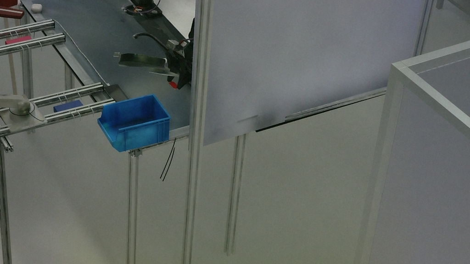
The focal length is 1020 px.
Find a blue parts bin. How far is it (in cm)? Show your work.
Location: (115, 118)
Edges: (102, 131), (169, 115)
Size in pixels = sqrt((169 - 102)**2 + (131 - 115)**2) = 69 px
Physical size ~ 25.6 cm
Depth = focal length * physical size / size in pixels = 1020 * 25.6 / 69 = 378.4 cm
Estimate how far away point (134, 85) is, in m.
4.14
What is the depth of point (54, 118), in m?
3.89
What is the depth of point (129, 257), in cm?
415.0
